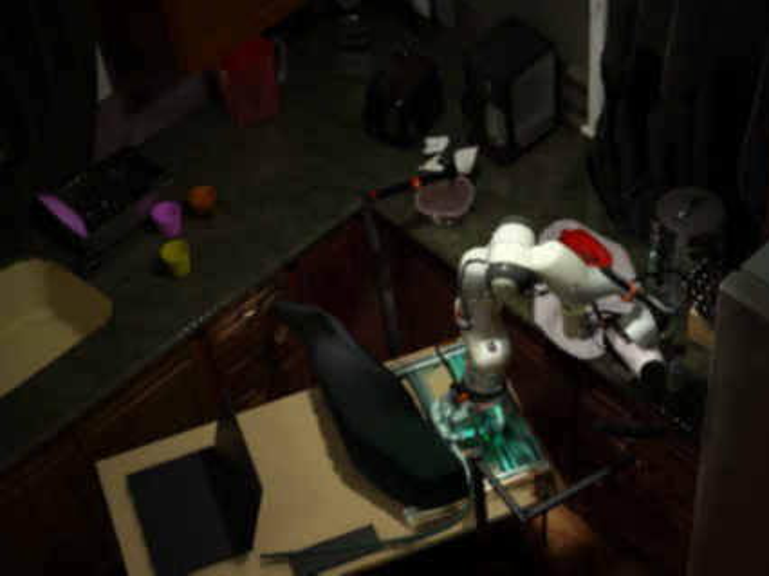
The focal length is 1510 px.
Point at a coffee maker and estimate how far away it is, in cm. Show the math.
Location: (506, 73)
Opposite edges: (505, 18), (512, 163)
Span in the image = sqrt((512 - 505)^2 + (163 - 18)^2) = 145 px
Actual span: about 44.8 cm
Depth = focal length * actual span / span in the image = 1510 * 44.8 / 145 = 466.5 cm
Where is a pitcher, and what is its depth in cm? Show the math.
Location: (255, 100)
Opposite edges: (222, 95), (288, 65)
Span in the image = sqrt((288 - 222)^2 + (95 - 65)^2) = 72 px
Actual span: about 23.6 cm
Depth = focal length * actual span / span in the image = 1510 * 23.6 / 72 = 494.9 cm
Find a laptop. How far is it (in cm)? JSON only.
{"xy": [192, 508], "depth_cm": 406.2}
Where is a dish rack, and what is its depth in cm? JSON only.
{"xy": [132, 217], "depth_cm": 452.8}
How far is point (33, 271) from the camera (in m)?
4.593
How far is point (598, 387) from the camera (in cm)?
426.3
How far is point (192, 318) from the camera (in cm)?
435.8
